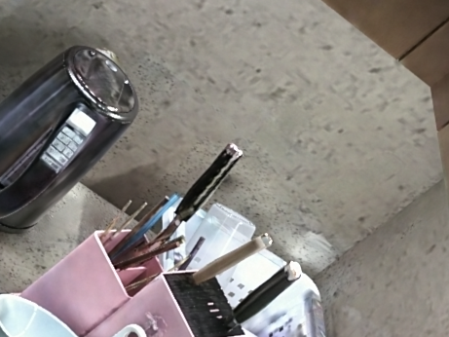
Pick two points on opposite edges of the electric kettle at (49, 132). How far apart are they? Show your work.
Real size ≈ 14.3 cm
Edge pixels: (10, 93), (88, 171)
Size in the image = √((88 - 10)² + (171 - 93)²) = 110 px
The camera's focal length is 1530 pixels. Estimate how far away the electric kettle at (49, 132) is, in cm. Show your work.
Distance from the camera = focal length · real size / size in the image = 1530 · 14.3 / 110 = 198.9 cm
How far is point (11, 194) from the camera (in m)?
1.912
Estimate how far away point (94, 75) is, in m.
1.946
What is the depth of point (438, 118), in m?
1.699
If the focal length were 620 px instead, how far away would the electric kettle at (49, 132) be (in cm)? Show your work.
Distance from the camera = focal length · real size / size in the image = 620 · 14.3 / 110 = 80.6 cm
